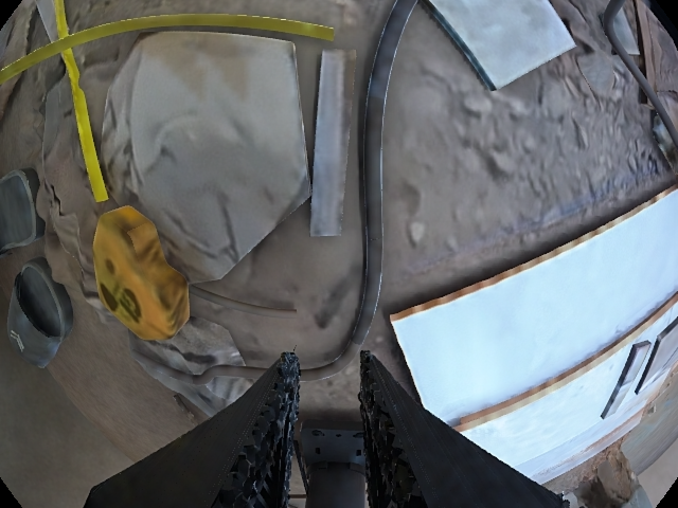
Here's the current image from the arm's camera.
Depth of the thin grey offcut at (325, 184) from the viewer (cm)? 14.7 cm
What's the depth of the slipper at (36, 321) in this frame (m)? 0.212 m
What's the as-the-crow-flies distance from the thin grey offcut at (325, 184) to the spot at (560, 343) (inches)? 8.8 in
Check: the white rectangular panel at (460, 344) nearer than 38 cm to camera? yes
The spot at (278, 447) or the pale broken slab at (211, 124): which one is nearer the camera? the spot at (278, 447)
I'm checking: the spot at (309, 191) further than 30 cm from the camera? no
